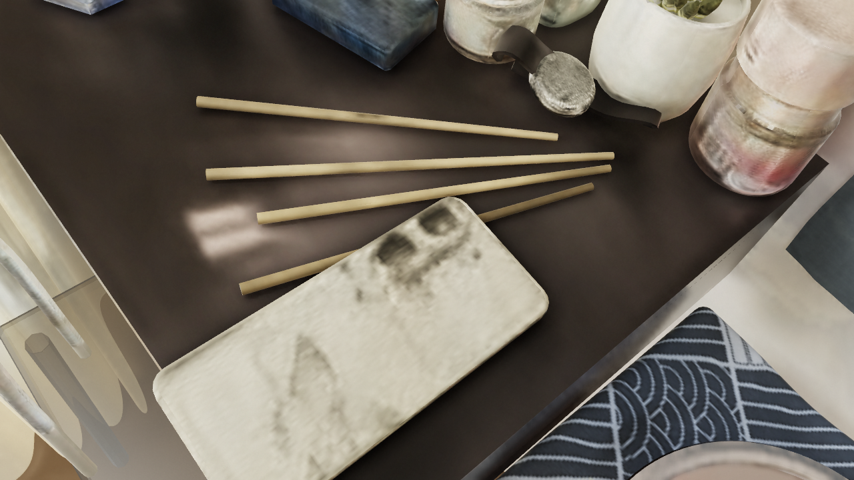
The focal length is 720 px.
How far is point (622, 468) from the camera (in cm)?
37.7
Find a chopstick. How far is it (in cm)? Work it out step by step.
Position in the image: (396, 197)
Endpoints: (257, 218), (611, 168)
Size in the image = √((611 - 257)² + (218 - 168)²) = 358 px
True size ≈ 19.0 cm
Depth = focal length × true size / size in the image = 720 × 19.0 / 358 = 38.2 cm
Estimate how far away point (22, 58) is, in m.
0.40
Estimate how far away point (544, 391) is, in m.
0.32
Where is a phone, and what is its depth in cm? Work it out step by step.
Position in the image: (295, 409)
Endpoints: (193, 457), (517, 260)
Size in the image = √((517 - 193)² + (457 - 260)²) = 379 px
True size ≈ 16.6 cm
Depth = focal length × true size / size in the image = 720 × 16.6 / 379 = 31.5 cm
